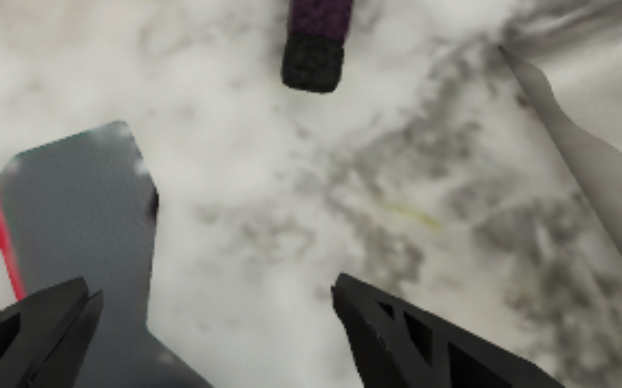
Operator: The spot at (417,327) — depth? Answer in a sentence.
Robot: It's roughly 9.8 cm from the lens.
Operator: I'm trying to figure out if the spot at (7,322) or the spot at (109,369) is closer to the camera. Which? Answer in a sentence.
Robot: It looks like the spot at (7,322) is nearer.
Operator: How far back from the lens is the spot at (607,67)? Tell me briefly.
Robot: Looks like 17.0 cm.
Operator: Could you estimate how far the spot at (89,195) is from the camera? Answer in a sentence.
Robot: I'd say 14.8 cm.
